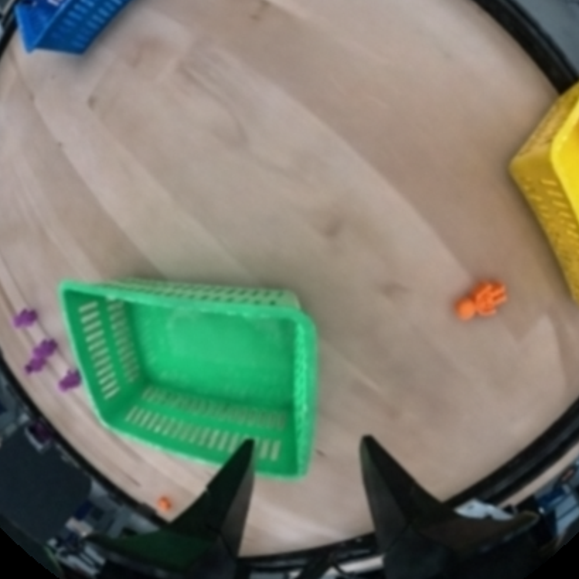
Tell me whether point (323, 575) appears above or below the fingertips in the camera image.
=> below
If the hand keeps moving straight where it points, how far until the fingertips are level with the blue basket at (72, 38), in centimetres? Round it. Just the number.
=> 7
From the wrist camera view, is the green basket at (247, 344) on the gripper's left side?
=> yep
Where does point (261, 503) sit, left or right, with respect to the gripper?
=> left
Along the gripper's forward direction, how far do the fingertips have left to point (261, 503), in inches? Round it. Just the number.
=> 3
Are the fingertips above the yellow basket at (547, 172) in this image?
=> nope
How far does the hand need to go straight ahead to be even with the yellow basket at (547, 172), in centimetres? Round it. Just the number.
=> 1
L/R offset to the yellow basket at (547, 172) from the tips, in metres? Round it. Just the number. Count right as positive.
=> 0.11
